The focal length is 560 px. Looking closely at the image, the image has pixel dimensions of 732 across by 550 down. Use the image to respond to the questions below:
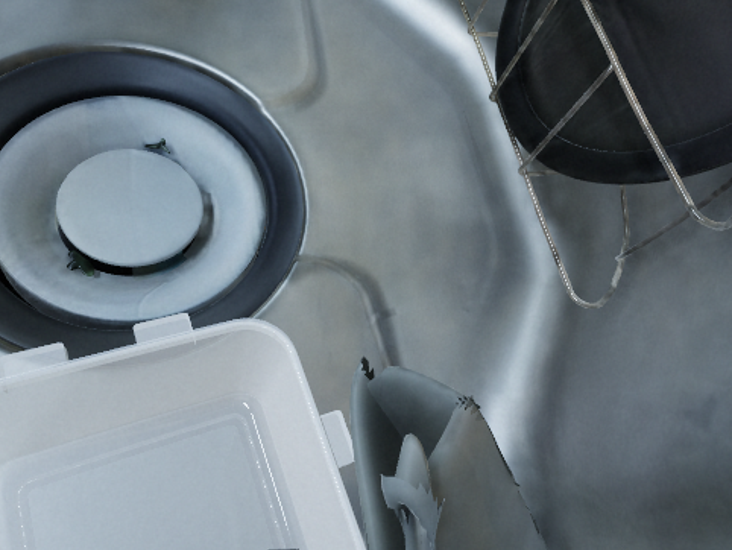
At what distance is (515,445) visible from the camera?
10.75 inches

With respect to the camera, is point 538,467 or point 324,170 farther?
point 324,170

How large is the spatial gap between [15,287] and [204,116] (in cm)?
14.3

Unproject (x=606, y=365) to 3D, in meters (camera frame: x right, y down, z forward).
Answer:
(0.108, 0.041, 0.248)

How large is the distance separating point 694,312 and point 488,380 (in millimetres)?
112

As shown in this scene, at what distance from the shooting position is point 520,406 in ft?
0.927

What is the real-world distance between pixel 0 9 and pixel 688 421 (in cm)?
38.9

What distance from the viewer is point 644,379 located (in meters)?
0.219

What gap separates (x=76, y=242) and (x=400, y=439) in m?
0.203

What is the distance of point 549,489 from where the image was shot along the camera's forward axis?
25.4 centimetres

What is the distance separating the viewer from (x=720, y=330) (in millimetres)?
194

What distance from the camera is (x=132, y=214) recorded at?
0.309 m

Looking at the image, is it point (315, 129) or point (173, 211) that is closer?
point (173, 211)

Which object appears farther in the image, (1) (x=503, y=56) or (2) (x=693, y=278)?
(1) (x=503, y=56)

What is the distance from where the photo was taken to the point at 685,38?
0.727ft

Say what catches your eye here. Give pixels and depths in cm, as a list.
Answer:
- small wire rack (658,151): 19.9 cm

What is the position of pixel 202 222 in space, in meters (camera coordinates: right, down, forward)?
(-0.097, -0.031, 0.335)

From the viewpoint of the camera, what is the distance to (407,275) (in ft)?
1.038
